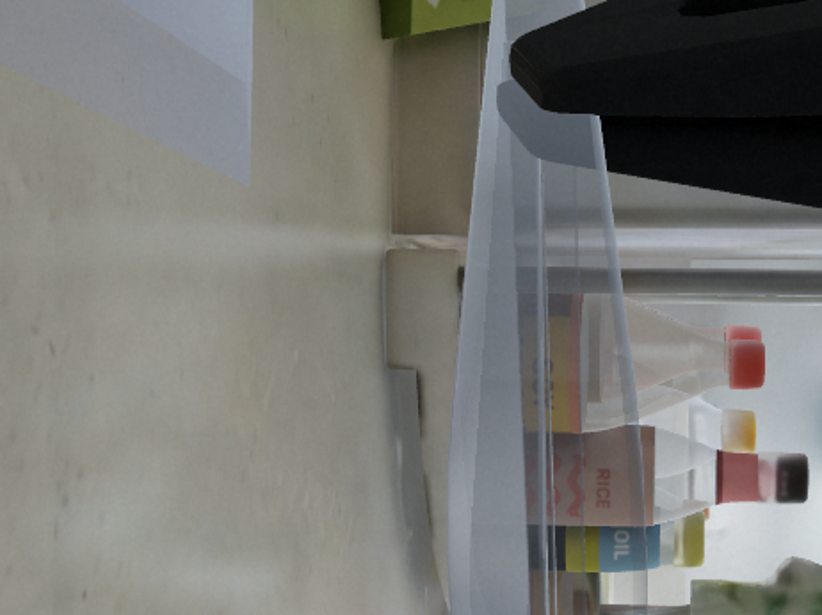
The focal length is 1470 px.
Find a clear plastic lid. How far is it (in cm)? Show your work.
Location: (572, 543)
Edge pixels: (452, 385), (634, 382)
Size in the image = sqrt((634 - 452)**2 + (385 - 382)**2) = 182 px
True size ~ 1.0 cm
Depth = focal length * true size / size in the image = 1470 * 1.0 / 182 = 8.1 cm
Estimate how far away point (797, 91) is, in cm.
12.2
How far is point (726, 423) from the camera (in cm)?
103.8
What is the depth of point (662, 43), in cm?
12.5
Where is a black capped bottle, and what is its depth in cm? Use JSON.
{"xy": [730, 475], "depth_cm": 92.5}
